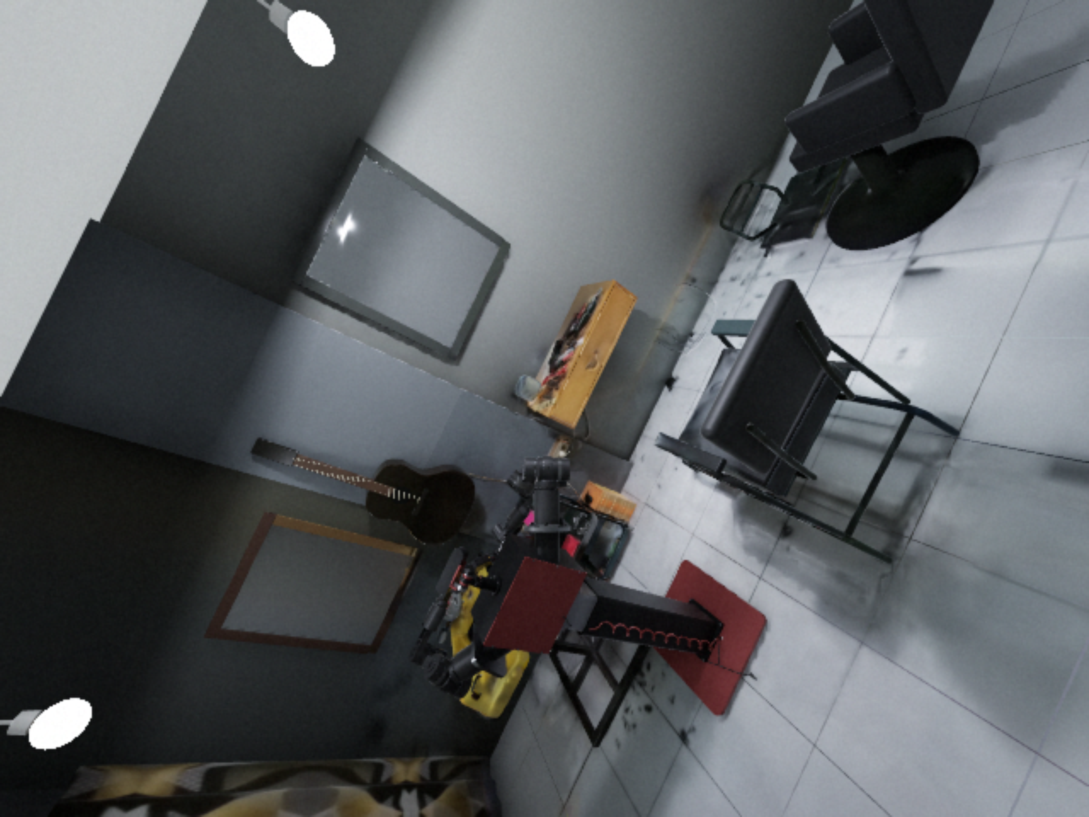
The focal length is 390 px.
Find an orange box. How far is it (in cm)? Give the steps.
Position in the image: (604, 497)
Edge pixels: (583, 491), (632, 512)
Apparent span = sqrt((632 - 583)^2 + (512 - 491)^2) = 53 px
Actual span: about 34.4 cm
Distance from the camera = focal length * actual span / apparent span = 390 * 34.4 / 53 = 253.1 cm
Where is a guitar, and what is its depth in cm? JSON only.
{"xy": [419, 504], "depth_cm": 197.2}
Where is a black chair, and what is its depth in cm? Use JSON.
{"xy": [747, 417], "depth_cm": 98.1}
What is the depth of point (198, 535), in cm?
170.8
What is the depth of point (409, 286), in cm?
187.5
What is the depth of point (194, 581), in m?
1.736
